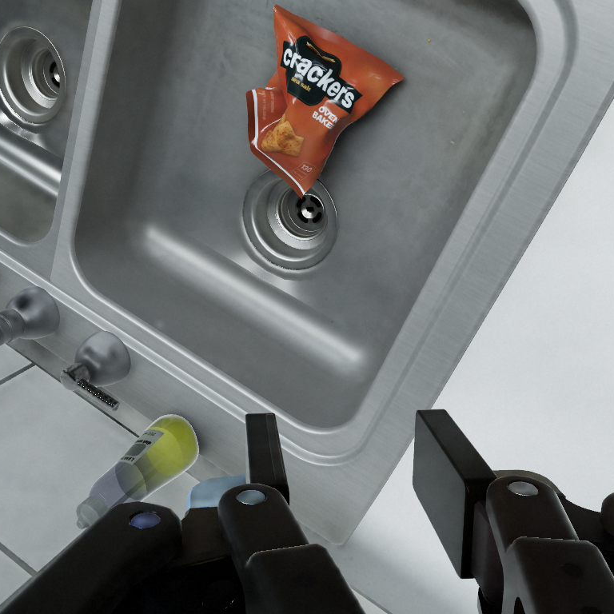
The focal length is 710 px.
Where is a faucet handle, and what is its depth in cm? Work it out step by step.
Location: (81, 373)
Edge pixels: (67, 367), (107, 408)
Size in the image = sqrt((107 - 67)**2 + (408 - 367)**2) = 57 px
Physical size ~ 6.0 cm
Depth = focal length * physical size / size in the image = 710 * 6.0 / 57 = 74.7 cm
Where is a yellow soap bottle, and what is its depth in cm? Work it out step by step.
Location: (173, 456)
Edge pixels: (127, 449), (163, 485)
Size in the image = sqrt((163 - 127)**2 + (485 - 449)**2) = 51 px
Physical size ~ 5.1 cm
Depth = focal length * physical size / size in the image = 710 * 5.1 / 51 = 71.0 cm
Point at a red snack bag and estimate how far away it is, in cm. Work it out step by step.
Location: (319, 65)
Edge pixels: (250, 146), (342, 37)
Size in the image = sqrt((342 - 250)**2 + (146 - 37)**2) = 143 px
Physical size ~ 13.1 cm
Depth = focal length * physical size / size in the image = 710 * 13.1 / 143 = 65.0 cm
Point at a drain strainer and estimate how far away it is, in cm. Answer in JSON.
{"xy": [312, 213], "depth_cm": 81.1}
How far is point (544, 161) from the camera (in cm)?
49.6
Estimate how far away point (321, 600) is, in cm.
9.1
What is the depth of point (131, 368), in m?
0.766
